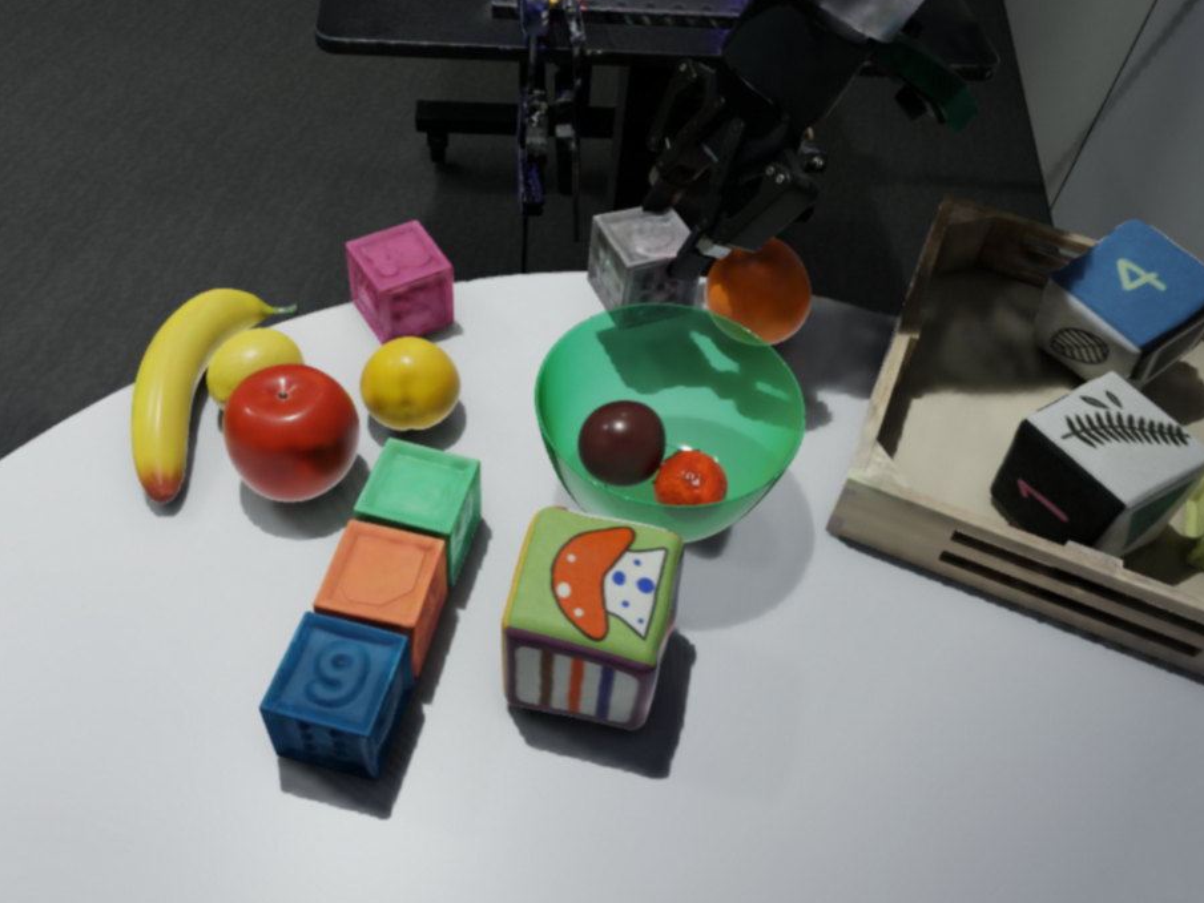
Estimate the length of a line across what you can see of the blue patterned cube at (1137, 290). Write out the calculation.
Physical span ≈ 10.3 cm
Opposite edges: (1077, 373), (1173, 242)
Span in pixels = √((1173 - 1077)² + (373 - 242)²) = 162 px
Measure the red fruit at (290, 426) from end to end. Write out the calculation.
Physical span ≈ 7.9 cm
Opposite edges: (275, 364), (308, 498)
Span in pixels = √((308 - 275)² + (498 - 364)²) = 138 px
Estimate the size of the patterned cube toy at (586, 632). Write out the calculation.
Physical span ≈ 10.3 cm
Opposite edges: (569, 715), (610, 517)
Span in pixels = √((610 - 569)² + (715 - 517)²) = 202 px
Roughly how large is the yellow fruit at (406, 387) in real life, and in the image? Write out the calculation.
Physical span ≈ 5.9 cm
Opposite edges: (375, 419), (443, 351)
Span in pixels = √((443 - 375)² + (419 - 351)²) = 96 px
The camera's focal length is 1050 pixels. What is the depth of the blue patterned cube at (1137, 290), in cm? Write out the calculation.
Depth = focal length × physical span / span in pixels = 1050 × 10.3 / 162 = 66.8 cm
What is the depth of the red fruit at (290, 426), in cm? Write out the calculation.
Depth = focal length × physical span / span in pixels = 1050 × 7.9 / 138 = 60.1 cm
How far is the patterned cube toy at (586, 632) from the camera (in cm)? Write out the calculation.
Depth = focal length × physical span / span in pixels = 1050 × 10.3 / 202 = 53.5 cm
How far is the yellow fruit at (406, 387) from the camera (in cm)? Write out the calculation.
Depth = focal length × physical span / span in pixels = 1050 × 5.9 / 96 = 64.5 cm
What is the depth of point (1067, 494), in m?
0.60
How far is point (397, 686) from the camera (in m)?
0.53
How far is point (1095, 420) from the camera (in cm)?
60.1
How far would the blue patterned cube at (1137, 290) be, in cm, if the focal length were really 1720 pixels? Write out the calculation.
Depth = focal length × physical span / span in pixels = 1720 × 10.3 / 162 = 109.4 cm
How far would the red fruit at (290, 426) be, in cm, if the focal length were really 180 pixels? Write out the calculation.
Depth = focal length × physical span / span in pixels = 180 × 7.9 / 138 = 10.3 cm
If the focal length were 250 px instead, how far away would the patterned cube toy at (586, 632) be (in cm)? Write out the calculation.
Depth = focal length × physical span / span in pixels = 250 × 10.3 / 202 = 12.7 cm
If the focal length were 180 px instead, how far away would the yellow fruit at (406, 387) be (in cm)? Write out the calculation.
Depth = focal length × physical span / span in pixels = 180 × 5.9 / 96 = 11.1 cm
